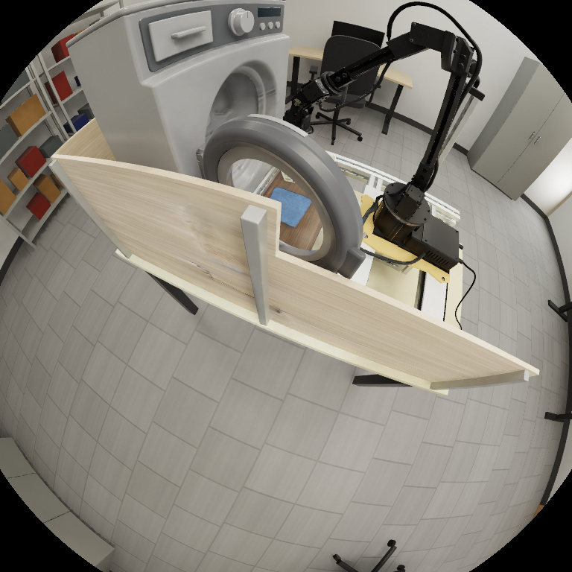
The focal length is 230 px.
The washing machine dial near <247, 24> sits one hundred seventy-two millimetres from the camera.
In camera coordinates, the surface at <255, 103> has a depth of three hundred ninety-eight millimetres.
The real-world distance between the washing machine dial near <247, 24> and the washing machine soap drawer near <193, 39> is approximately one hundred two millimetres.
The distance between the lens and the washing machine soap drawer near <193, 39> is one hundred forty-one millimetres.
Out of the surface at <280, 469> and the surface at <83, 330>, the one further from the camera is the surface at <83, 330>.
